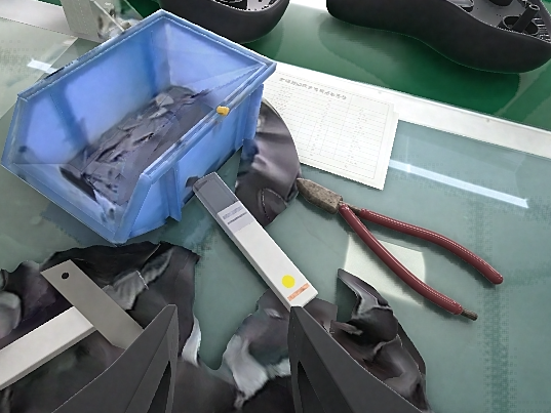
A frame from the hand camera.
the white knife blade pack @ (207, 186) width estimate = 23 millimetres.
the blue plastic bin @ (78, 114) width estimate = 136 millimetres.
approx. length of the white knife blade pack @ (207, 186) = 123 millimetres.
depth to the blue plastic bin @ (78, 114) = 273 millimetres.
